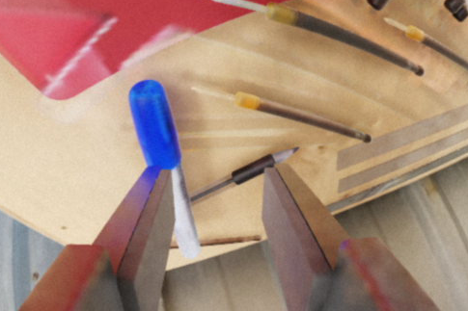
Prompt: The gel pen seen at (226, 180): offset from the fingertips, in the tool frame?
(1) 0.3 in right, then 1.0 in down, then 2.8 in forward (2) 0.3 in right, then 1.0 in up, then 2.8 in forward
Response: 1

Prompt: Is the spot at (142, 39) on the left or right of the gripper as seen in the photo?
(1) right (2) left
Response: 2

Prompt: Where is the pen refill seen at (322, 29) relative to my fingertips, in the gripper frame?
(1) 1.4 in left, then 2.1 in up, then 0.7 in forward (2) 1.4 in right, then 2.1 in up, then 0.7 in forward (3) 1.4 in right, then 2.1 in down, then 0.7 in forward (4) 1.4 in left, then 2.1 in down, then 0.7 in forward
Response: 2

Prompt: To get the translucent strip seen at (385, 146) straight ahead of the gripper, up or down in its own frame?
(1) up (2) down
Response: 2

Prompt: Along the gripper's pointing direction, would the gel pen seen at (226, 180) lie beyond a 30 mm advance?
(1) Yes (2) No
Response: 1

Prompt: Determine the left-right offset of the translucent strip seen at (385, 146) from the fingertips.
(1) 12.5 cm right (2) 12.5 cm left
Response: 1

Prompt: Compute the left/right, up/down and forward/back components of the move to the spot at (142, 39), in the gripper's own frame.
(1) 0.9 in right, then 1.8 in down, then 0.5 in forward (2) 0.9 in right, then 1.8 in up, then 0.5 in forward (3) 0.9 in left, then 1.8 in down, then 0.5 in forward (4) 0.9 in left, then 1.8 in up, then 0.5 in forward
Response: 4

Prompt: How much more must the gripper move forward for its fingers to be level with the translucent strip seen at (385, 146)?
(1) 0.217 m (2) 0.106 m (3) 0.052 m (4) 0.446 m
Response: 2

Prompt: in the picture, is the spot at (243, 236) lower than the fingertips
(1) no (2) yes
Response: 2

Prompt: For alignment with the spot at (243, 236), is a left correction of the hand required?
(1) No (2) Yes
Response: 1

